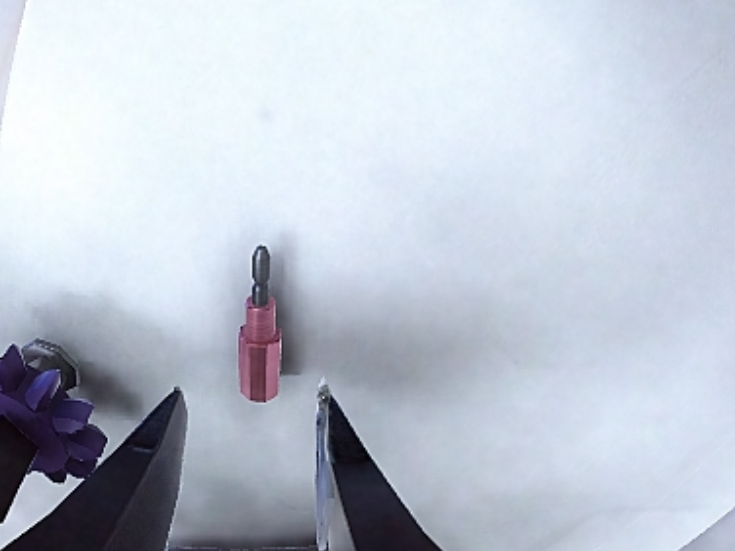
How far is the surface at (63, 43) from me, looking through this camera?
about 7.7 cm

How much is the distance from the pink cylinder seen at (260, 354) to the purple gear seen at (47, 438)?
about 6.0 cm

Give the depth of the purple gear seen at (47, 438) relative to the camera.
about 9.7 cm

Find the distance between the surface at (370, 167) and the camera.
about 9.9 cm

I'd like the distance from the camera to the pink cylinder seen at (260, 354).
about 11.0 cm

